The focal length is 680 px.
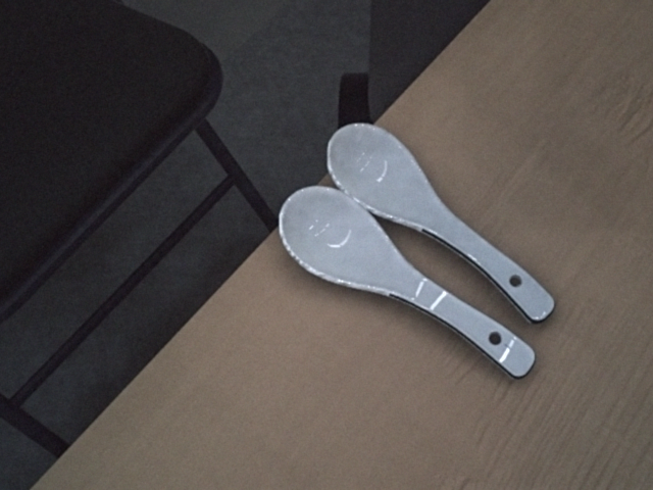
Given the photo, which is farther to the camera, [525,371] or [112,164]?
[112,164]

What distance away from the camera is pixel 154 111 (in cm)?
62.9

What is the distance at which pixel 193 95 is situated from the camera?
651 mm

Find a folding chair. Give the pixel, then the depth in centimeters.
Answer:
(61, 120), 62.1 centimeters

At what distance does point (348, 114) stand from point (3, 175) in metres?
0.46

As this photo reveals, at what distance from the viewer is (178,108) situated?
64.2 cm

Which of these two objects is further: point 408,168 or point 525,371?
point 408,168

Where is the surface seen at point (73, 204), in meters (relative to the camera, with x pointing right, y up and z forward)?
(-0.217, 0.035, 0.588)

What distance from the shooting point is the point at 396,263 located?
0.32 metres

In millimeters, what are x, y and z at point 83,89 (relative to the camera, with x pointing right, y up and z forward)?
(-228, 146, 640)

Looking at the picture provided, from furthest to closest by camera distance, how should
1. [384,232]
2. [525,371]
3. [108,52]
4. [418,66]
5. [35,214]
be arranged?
[418,66] → [108,52] → [35,214] → [384,232] → [525,371]

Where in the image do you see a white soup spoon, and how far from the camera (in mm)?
(332,250), 333 mm

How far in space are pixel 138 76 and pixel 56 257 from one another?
0.19m

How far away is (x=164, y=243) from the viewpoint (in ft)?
2.91

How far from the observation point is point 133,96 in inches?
24.90

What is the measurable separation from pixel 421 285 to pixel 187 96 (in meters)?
0.41

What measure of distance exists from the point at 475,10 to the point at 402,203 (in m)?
0.50

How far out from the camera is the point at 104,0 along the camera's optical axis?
0.71 metres

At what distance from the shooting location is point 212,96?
669 millimetres
